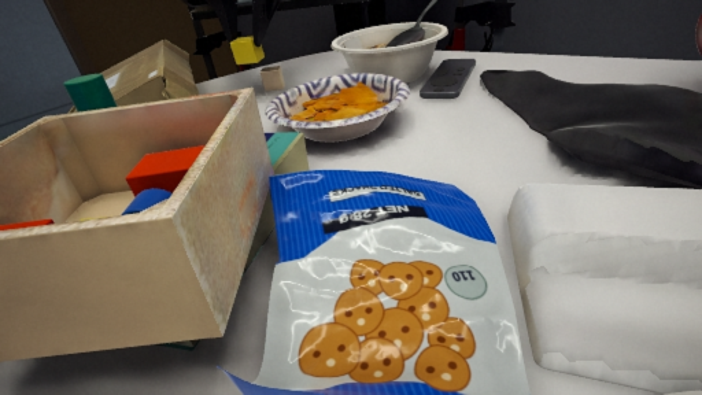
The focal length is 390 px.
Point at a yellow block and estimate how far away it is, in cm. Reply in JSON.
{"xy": [248, 50], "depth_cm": 49.6}
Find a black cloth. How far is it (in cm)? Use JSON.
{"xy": [654, 133], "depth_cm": 27.2}
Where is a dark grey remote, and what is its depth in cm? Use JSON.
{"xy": [450, 84], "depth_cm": 46.5}
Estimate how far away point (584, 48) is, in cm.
140.9
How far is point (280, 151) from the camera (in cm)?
29.2
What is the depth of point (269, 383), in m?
0.157
